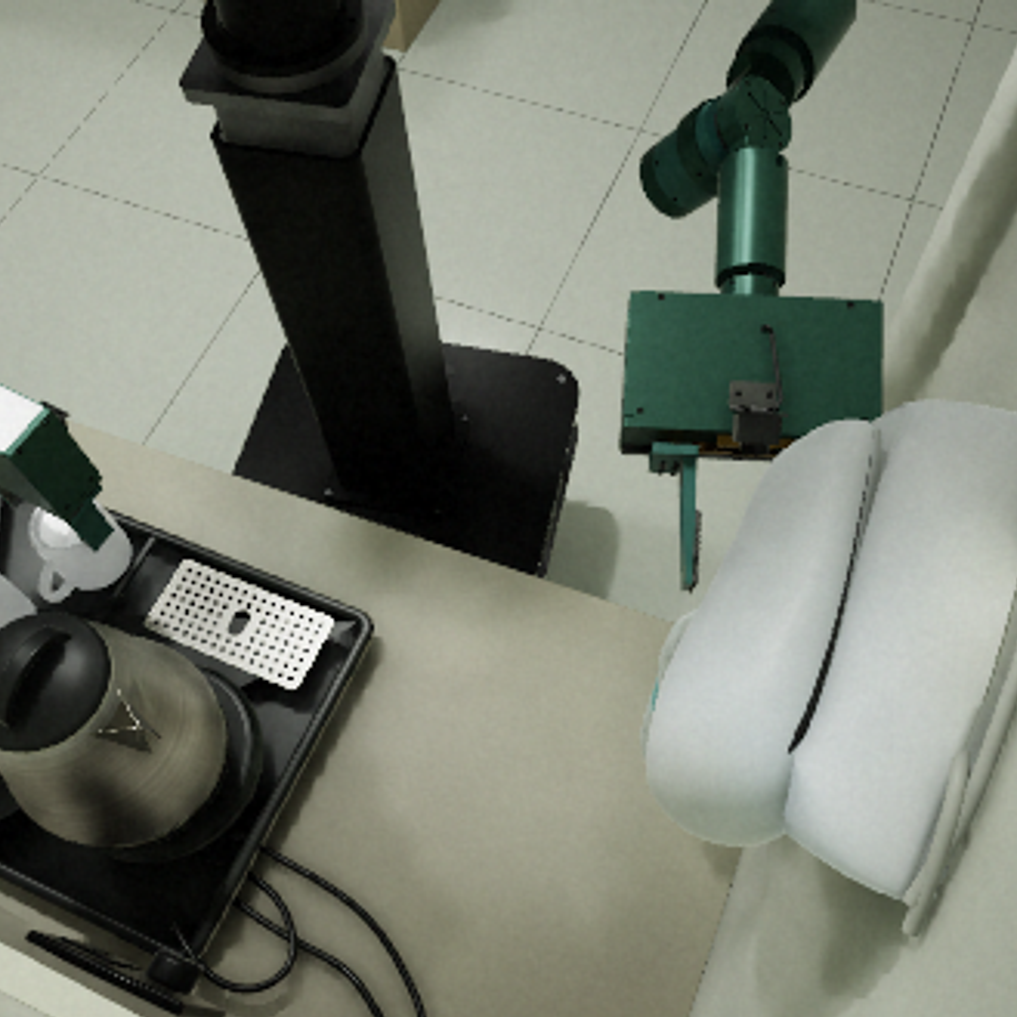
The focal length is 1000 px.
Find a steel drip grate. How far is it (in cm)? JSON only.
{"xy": [236, 598], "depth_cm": 87.7}
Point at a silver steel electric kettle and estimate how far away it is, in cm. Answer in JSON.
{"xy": [134, 755], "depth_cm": 67.3}
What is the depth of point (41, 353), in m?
2.054
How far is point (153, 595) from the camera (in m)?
0.913
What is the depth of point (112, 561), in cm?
87.5
